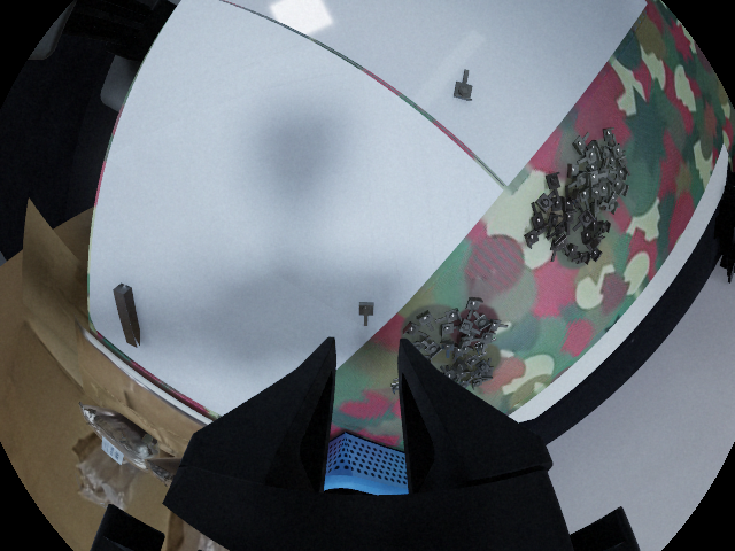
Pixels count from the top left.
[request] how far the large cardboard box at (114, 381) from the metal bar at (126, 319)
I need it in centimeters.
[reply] 13.6
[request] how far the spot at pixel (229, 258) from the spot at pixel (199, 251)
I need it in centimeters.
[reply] 2.0
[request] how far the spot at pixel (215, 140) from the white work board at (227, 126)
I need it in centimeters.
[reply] 1.0
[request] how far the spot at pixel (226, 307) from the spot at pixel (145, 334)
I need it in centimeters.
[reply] 9.5
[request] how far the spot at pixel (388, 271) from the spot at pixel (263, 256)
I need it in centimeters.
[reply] 6.6
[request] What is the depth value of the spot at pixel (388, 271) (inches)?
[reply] 5.6
